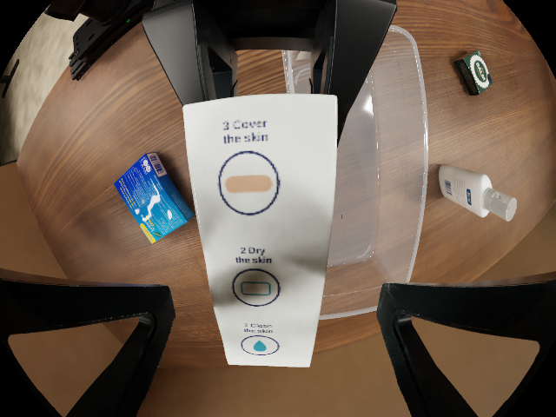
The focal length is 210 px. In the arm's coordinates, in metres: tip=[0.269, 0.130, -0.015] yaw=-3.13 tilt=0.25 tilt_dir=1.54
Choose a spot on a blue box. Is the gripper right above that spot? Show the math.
Blue box: pixel (159, 215)
Spot straight below the gripper: (277, 222)
Offset right in the picture ≈ -0.166 m
Offset up in the picture ≈ -0.044 m (measured in the arm's xy plane; from this camera angle, the point appears above the landing spot)
Picture right, in the arm's axes = (cos(yaw), sin(yaw)) = (cos(-3.13), sin(-3.13)) = (-1.000, -0.012)
Picture up, in the arm's axes = (-sin(yaw), cos(yaw)) = (0.012, -1.000)
Move = offset right * picture right + offset up * picture up = -0.166 * (-1.000, -0.012) + (-0.044) * (0.012, -1.000) = (0.165, 0.046) m
Goal = tip + move = (0.269, 0.130) + (0.165, 0.046) = (0.434, 0.176) m
Length of the move = sqrt(0.165^2 + 0.046^2) = 0.171 m
Lined up (within 0.02 m)? 0.171 >= 0.02, so no
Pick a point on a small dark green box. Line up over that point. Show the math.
Small dark green box: pixel (477, 79)
Spot straight below the gripper: (277, 222)
Offset right in the picture ≈ 0.319 m
Offset up in the picture ≈ 0.189 m
Picture right, in the arm's axes = (cos(yaw), sin(yaw)) = (cos(-3.13), sin(-3.13)) = (-1.000, -0.012)
Picture up, in the arm's axes = (-sin(yaw), cos(yaw)) = (0.012, -1.000)
Move = offset right * picture right + offset up * picture up = 0.319 * (-1.000, -0.012) + 0.189 * (0.012, -1.000) = (-0.317, -0.193) m
Goal = tip + move = (0.269, 0.130) + (-0.317, -0.193) = (-0.048, -0.063) m
Length of the move = sqrt((-0.317)^2 + (-0.193)^2) = 0.371 m
Lined up before moving (within 0.02 m)? 0.371 >= 0.02, so no
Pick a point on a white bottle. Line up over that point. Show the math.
White bottle: pixel (465, 180)
Spot straight below the gripper: (277, 222)
Offset right in the picture ≈ 0.251 m
Offset up in the picture ≈ 0.022 m
Picture right, in the arm's axes = (cos(yaw), sin(yaw)) = (cos(-3.13), sin(-3.13)) = (-1.000, -0.012)
Picture up, in the arm's axes = (-sin(yaw), cos(yaw)) = (0.012, -1.000)
Move = offset right * picture right + offset up * picture up = 0.251 * (-1.000, -0.012) + 0.022 * (0.012, -1.000) = (-0.251, -0.025) m
Goal = tip + move = (0.269, 0.130) + (-0.251, -0.025) = (0.018, 0.105) m
Length of the move = sqrt((-0.251)^2 + (-0.025)^2) = 0.252 m
Lined up before moving (within 0.02 m)? 0.252 >= 0.02, so no
